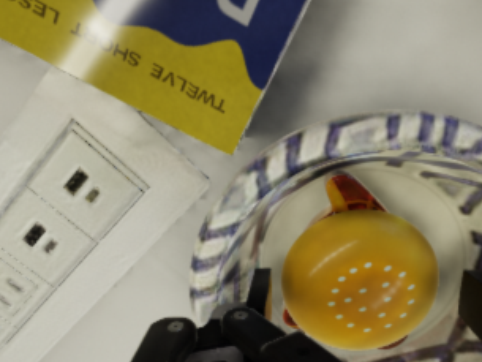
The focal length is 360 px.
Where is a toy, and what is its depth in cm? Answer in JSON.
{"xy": [340, 196], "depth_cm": 15.4}
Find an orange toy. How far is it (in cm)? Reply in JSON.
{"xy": [375, 297], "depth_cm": 15.0}
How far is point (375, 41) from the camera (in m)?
0.147
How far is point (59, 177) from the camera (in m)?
0.168
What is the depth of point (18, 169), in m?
0.167
